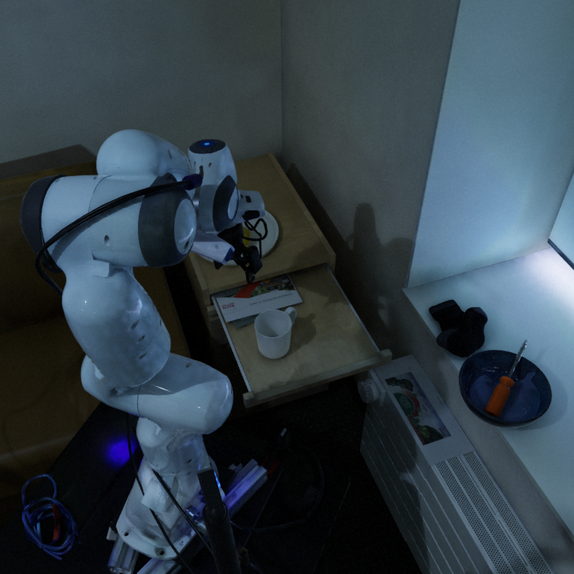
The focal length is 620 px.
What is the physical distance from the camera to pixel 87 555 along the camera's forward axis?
1184 millimetres

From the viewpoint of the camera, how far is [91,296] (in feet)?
2.376

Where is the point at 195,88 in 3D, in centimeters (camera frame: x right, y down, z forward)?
(-30.6, -66.8, 207.3)

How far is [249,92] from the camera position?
2.159 metres

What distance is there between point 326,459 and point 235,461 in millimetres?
873

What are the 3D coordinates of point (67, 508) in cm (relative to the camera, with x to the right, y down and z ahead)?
(-45.0, 45.4, 126.4)

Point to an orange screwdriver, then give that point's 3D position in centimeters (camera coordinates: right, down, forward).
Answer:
(499, 395), at (44.4, 22.7, 134.0)

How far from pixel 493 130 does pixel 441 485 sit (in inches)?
31.10

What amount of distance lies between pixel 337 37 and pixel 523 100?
21.84 inches

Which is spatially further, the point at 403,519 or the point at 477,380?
the point at 403,519

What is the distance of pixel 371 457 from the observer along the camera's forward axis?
187.0cm

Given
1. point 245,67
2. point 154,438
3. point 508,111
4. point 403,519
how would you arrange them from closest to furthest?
point 154,438
point 508,111
point 403,519
point 245,67

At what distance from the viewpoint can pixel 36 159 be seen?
6.687ft

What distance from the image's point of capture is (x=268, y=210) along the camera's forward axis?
192.1 cm

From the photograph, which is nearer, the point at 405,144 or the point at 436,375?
the point at 405,144

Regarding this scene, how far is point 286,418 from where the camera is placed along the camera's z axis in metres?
2.238

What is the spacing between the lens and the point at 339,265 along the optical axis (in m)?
2.104

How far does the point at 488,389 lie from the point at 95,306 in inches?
38.26

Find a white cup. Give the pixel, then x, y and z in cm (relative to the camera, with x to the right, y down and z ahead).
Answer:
(267, 327), at (-5.0, 10.2, 158.9)
